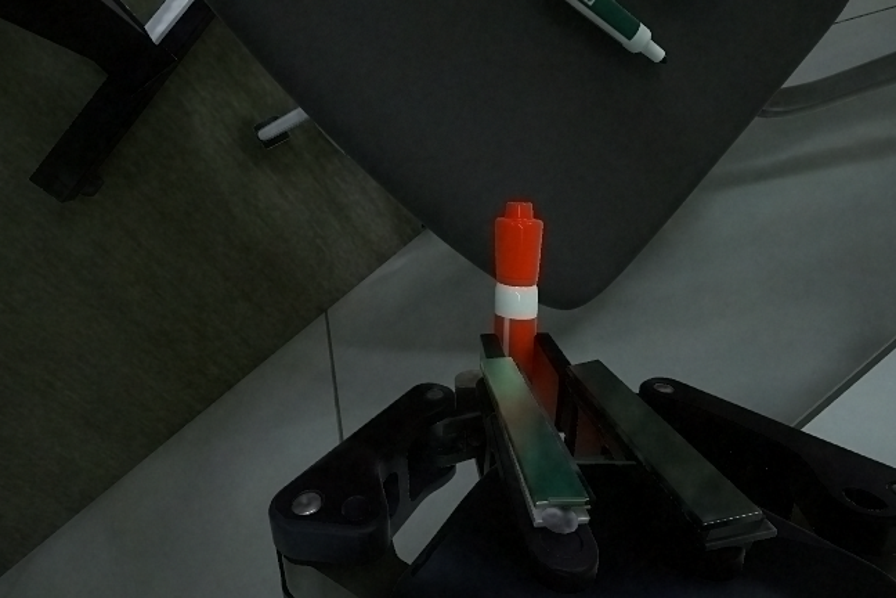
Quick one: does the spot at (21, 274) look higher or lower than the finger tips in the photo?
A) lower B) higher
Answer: B)
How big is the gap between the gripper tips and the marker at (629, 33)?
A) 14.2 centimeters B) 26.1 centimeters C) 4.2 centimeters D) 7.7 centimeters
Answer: B)
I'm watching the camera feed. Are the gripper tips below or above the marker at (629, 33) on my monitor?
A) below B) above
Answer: A)
